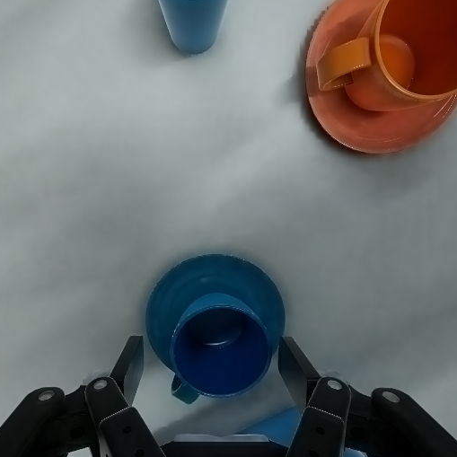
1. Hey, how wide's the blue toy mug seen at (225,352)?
0.058 m
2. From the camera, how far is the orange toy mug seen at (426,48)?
0.147 m
